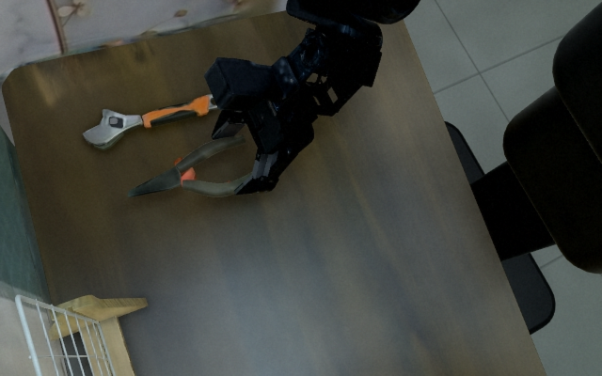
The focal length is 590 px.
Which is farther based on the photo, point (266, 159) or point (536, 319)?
point (536, 319)

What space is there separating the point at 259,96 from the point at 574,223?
0.32m

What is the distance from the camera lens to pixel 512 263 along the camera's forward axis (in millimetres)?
1452

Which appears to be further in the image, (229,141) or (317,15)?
(229,141)

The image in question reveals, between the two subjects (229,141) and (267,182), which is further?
(229,141)

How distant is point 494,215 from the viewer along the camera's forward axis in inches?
40.13

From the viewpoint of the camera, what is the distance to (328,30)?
625 mm

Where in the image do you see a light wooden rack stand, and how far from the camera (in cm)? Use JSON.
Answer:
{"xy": [110, 324], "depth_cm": 75.7}

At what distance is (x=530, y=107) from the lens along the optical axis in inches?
21.88

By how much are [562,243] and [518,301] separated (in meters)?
0.93

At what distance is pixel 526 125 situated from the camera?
0.55 meters

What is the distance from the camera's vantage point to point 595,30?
0.41 m

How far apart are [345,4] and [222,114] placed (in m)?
0.23

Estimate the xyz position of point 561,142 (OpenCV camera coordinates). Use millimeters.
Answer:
(224, -39, 511)

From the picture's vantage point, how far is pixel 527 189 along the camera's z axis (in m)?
0.58

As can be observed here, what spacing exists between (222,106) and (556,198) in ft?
1.08

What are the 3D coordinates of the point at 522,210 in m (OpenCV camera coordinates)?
(0.350, 0.035, 0.939)

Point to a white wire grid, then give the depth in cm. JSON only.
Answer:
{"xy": [26, 299], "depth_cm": 44.7}

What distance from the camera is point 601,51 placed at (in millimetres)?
407
